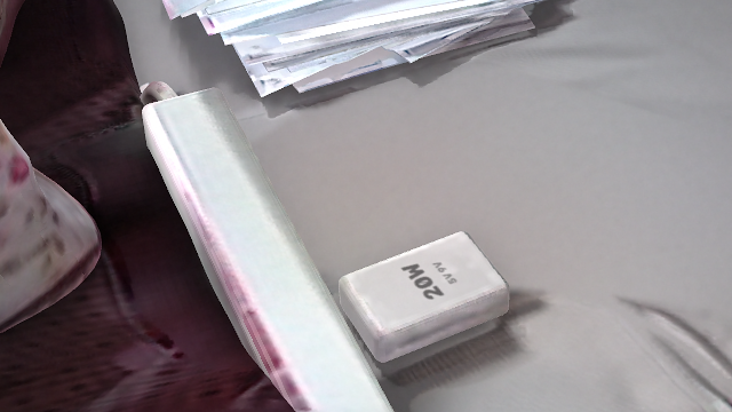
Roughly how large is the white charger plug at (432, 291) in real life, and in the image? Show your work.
Real size ≈ 6.0 cm
Opposite edges: (352, 323), (495, 266)
Apparent size = √((495 - 352)² + (323 - 266)²) = 154 px
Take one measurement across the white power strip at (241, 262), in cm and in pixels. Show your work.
Real size ≈ 4.0 cm
Opposite edges: (209, 280), (298, 232)
Apparent size = √((298 - 209)² + (280 - 232)²) = 101 px
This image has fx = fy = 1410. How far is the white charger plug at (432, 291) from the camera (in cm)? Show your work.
Depth = focal length · real size / apparent size = 1410 · 6.0 / 154 = 54.9 cm
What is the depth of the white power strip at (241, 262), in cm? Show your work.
Depth = focal length · real size / apparent size = 1410 · 4.0 / 101 = 55.8 cm
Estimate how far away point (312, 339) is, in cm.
51.8
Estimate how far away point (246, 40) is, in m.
0.653
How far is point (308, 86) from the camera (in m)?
0.659
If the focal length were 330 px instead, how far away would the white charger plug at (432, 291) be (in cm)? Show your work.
Depth = focal length · real size / apparent size = 330 · 6.0 / 154 = 12.9 cm
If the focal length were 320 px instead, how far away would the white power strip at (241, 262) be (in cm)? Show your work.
Depth = focal length · real size / apparent size = 320 · 4.0 / 101 = 12.7 cm
